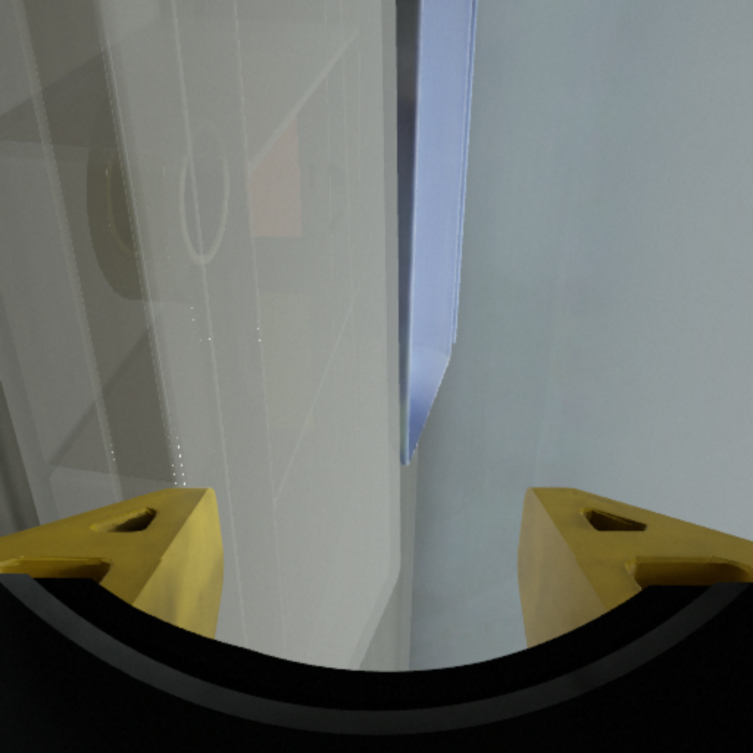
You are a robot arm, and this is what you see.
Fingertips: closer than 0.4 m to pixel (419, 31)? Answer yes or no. Yes
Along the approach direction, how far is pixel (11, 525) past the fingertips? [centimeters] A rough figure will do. 6 cm
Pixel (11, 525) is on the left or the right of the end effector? Left
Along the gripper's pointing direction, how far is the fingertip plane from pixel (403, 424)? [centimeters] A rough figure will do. 16 cm
